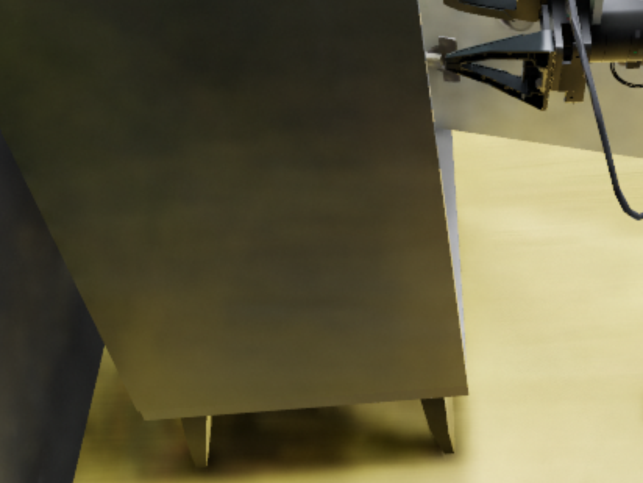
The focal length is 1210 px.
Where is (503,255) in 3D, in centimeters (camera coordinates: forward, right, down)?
(139.9, 21.1, 1.6)

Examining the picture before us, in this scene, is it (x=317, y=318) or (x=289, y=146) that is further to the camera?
(x=317, y=318)

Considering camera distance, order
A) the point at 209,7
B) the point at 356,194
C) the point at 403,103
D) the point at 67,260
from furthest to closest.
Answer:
the point at 67,260
the point at 356,194
the point at 403,103
the point at 209,7

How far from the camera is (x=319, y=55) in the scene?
2.763 ft

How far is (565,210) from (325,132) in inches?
24.06

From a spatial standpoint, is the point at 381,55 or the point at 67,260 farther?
the point at 67,260

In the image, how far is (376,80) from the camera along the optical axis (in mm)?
857

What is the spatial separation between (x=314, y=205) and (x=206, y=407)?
11.59 inches

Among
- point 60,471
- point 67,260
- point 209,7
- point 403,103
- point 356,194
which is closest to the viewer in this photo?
point 209,7

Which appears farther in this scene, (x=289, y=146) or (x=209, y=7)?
(x=289, y=146)

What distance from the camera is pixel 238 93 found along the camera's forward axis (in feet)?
2.851

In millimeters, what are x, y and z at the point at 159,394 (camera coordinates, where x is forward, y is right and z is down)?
(1139, -152, 144)

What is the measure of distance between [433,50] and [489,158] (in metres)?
0.272

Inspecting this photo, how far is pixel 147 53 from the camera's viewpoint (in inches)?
33.30

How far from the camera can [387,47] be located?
835mm

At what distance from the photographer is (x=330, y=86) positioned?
86.2 cm

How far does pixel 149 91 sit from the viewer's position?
2.856ft

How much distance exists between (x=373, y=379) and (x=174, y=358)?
0.184 meters

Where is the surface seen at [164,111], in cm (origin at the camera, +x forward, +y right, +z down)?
(88.4, -11.4, -9.4)

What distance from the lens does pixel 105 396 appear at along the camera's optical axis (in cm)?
135.6

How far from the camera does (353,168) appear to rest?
919mm

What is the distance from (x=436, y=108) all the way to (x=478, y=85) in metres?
0.067

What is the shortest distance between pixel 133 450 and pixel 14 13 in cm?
60.6
